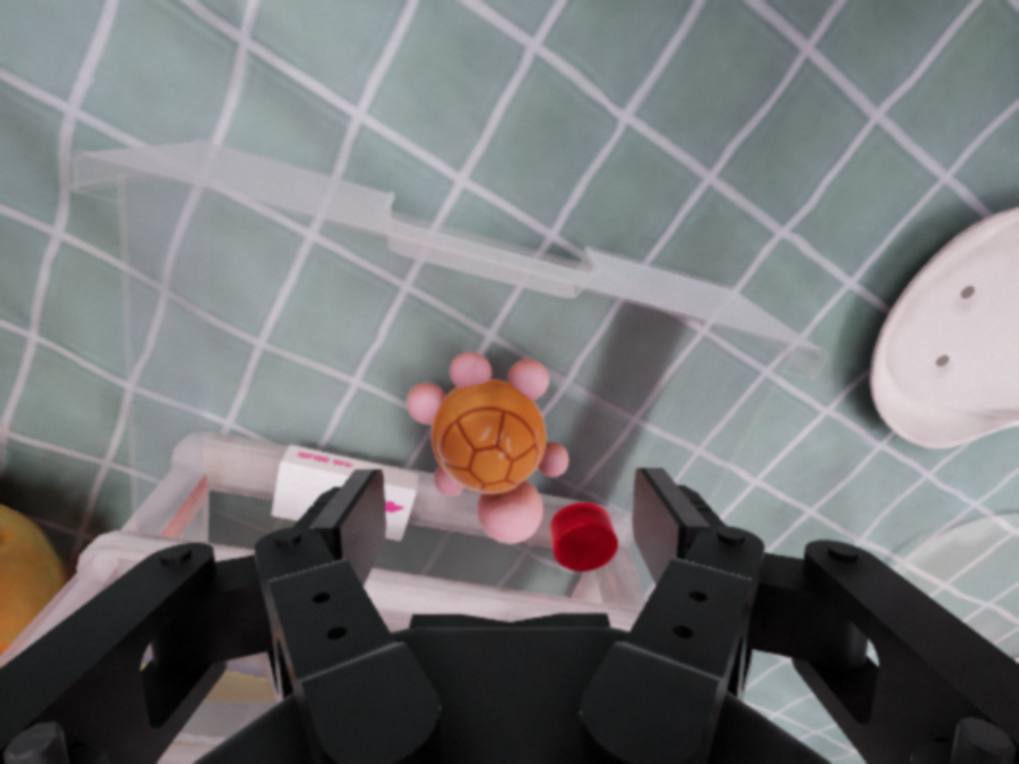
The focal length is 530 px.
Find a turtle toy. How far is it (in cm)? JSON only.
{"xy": [465, 422], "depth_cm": 19.6}
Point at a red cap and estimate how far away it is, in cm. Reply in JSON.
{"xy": [593, 537], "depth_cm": 25.8}
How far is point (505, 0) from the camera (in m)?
0.166
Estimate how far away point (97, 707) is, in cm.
7.1
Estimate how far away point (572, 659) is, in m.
0.073
